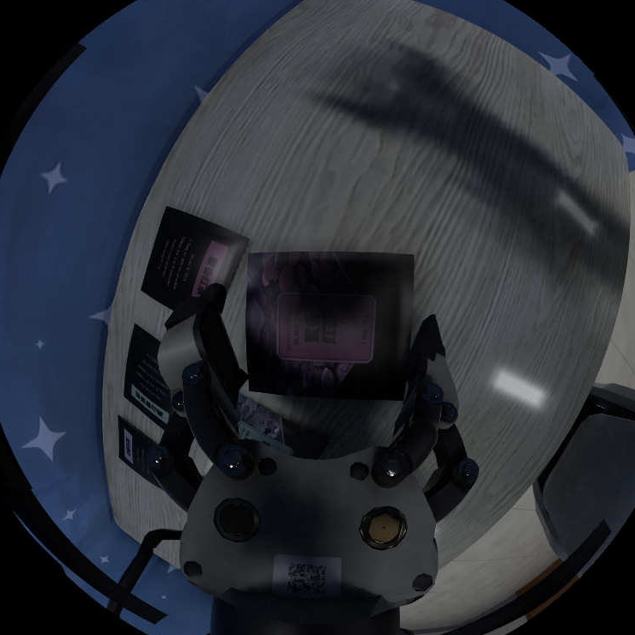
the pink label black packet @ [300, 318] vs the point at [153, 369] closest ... pink label black packet @ [300, 318]
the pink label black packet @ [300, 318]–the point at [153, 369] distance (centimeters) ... 16.1
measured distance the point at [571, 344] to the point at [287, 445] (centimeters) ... 28.0
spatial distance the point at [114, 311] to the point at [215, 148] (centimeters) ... 18.4
